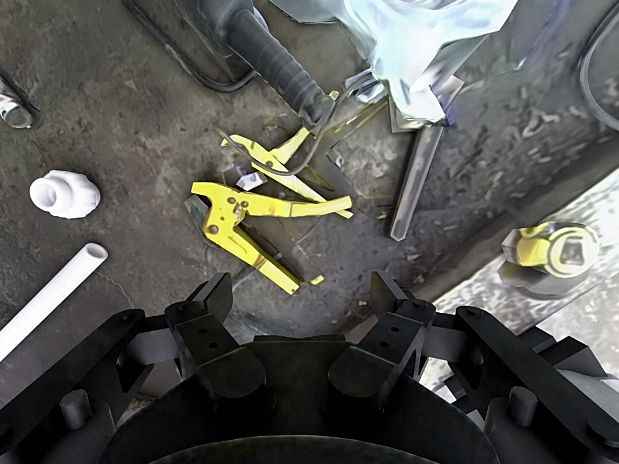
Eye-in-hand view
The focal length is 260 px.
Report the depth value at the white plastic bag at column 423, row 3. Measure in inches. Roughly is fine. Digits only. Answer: 12
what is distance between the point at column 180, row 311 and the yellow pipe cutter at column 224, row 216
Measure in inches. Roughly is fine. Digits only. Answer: 11
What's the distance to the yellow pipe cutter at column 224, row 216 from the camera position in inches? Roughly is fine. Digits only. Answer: 14
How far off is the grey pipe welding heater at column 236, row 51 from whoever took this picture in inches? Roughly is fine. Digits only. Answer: 11
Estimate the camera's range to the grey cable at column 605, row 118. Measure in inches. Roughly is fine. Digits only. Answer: 13
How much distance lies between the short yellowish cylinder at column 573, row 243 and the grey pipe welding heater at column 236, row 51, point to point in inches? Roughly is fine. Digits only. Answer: 16
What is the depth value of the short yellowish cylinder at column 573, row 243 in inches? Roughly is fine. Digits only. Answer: 12
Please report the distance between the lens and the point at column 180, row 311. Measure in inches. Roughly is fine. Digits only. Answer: 4
